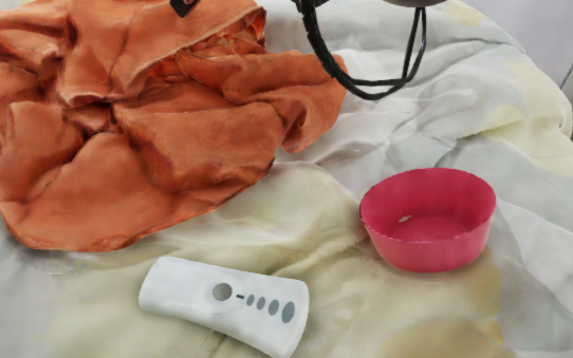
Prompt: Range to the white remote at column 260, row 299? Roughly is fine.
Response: The depth is 40 cm.

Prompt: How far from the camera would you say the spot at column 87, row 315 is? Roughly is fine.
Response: The depth is 42 cm.

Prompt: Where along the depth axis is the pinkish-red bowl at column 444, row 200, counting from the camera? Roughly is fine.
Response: 53 cm or so.

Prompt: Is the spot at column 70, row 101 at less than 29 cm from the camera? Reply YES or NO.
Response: NO

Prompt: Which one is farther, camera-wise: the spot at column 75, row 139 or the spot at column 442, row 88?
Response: The spot at column 442, row 88 lies farther out.

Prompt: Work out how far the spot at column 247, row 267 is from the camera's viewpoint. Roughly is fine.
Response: 44 cm from the camera.

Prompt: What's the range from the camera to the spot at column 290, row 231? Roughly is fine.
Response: Close to 50 cm.

